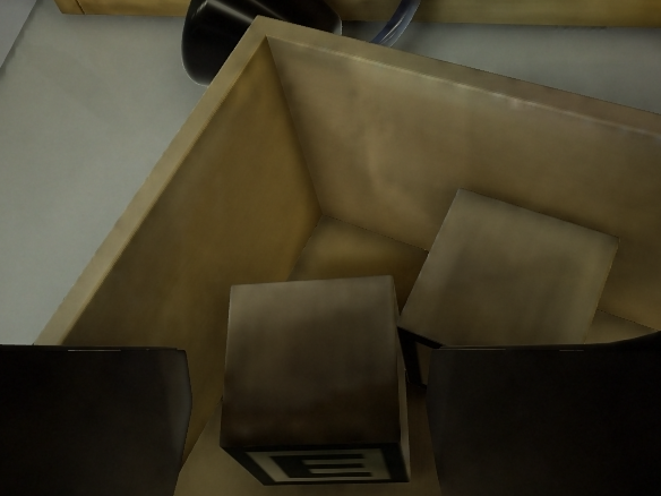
**What depth would a depth sensor at the camera report for pixel 283,372?**
120 millimeters

**Say which is more distant from the camera: pixel 238,107 or pixel 37,44.**
pixel 37,44

**Where along the depth axis is the letter cube at pixel 297,379, counting from the camera?**
119 millimeters

**how far pixel 238,107 from the letter cube at pixel 297,379**
46 millimeters

**From where this photo was taken, how far away is pixel 565,75?**
184 millimeters

**What's the distance from my viewpoint to pixel 451,230?**
129 millimeters

**how far between pixel 451,230 and pixel 565,75**
79 millimeters

